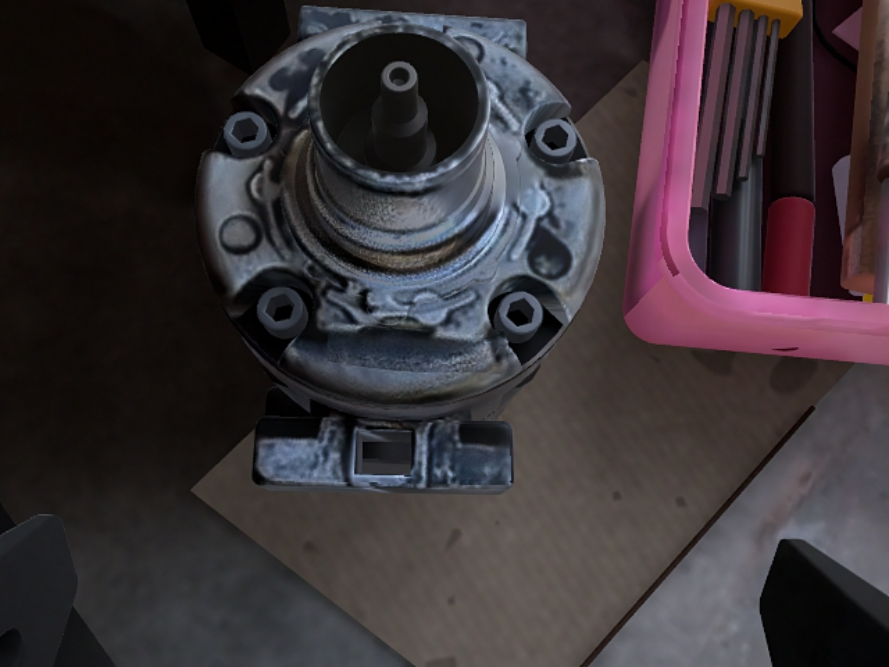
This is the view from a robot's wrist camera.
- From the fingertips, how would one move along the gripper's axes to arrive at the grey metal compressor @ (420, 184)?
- Estimate: 3 mm left, 27 mm up and 84 mm forward.
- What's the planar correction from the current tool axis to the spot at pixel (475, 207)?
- Needs 11 mm right and 11 mm up to point at the spot at pixel (475, 207).
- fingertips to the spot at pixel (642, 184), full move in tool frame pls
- The fingertips will meet the spot at pixel (642, 184) after a gripper-frame move of 103 mm right, 50 mm down and 307 mm forward.
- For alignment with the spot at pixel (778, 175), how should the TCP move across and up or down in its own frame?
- To center the spot at pixel (778, 175) on the tool axis, the gripper moves 174 mm right and 46 mm down.
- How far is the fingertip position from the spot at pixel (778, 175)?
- About 358 mm straight-line.
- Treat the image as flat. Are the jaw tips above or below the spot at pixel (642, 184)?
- The jaw tips appear below the spot at pixel (642, 184) in the image.
